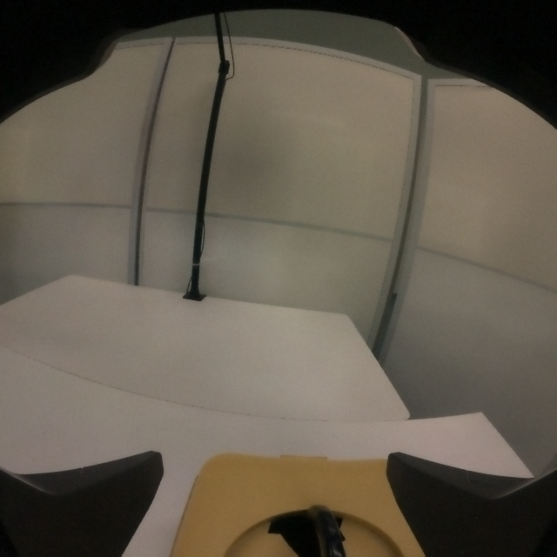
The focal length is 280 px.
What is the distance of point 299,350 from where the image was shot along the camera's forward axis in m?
0.734

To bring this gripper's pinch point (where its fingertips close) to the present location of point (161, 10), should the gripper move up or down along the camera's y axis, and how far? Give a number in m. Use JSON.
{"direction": "up", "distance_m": 0.087}

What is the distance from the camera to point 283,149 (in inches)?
36.18

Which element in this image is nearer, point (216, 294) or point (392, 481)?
point (392, 481)

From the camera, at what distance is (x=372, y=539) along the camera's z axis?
123mm

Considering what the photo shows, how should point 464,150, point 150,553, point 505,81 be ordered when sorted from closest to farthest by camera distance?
point 505,81 → point 150,553 → point 464,150

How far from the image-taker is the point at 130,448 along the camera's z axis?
12.93 inches

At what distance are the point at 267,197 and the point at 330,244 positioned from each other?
28.5cm

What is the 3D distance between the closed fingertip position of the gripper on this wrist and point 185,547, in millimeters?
110

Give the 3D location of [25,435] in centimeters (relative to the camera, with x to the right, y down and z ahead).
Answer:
(-40.0, 24.9, 26.3)

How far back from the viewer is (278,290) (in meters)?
1.056

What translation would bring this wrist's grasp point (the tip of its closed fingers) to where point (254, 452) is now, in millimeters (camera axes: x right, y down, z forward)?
(-36, 200, 294)

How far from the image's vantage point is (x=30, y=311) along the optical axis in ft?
2.038

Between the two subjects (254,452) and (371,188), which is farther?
(371,188)

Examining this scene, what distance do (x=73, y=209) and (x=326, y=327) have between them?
111.1 centimetres

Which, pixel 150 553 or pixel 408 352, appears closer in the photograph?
pixel 150 553

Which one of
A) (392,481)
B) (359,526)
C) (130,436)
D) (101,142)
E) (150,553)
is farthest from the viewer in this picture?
(101,142)

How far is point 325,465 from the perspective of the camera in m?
0.184

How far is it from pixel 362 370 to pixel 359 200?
0.608m

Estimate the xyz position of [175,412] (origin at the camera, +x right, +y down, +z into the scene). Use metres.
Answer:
(-0.181, 0.236, 0.430)

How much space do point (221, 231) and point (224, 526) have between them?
94.2 centimetres

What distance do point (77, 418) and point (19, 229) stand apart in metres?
1.171

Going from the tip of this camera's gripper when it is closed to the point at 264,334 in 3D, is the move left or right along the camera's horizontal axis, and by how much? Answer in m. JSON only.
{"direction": "left", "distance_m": 0.040}

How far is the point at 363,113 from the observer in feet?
2.897

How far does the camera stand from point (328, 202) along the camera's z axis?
38.29 inches

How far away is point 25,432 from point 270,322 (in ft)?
2.412

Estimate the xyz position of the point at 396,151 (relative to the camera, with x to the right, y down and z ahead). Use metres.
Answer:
(0.446, -0.479, 0.922)
